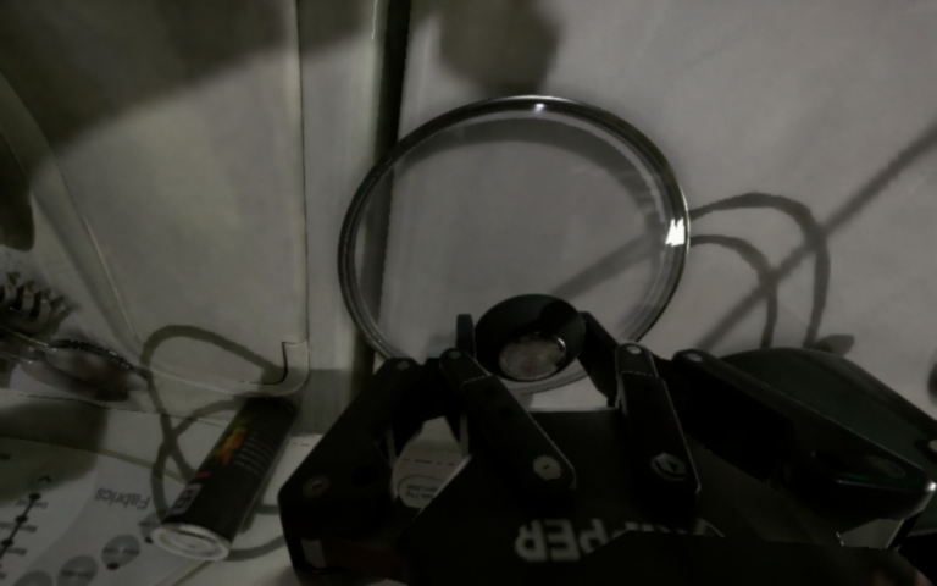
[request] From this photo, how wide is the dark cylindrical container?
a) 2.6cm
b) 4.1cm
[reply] b)
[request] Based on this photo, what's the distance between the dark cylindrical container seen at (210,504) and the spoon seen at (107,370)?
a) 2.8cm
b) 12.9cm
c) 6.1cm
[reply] b)
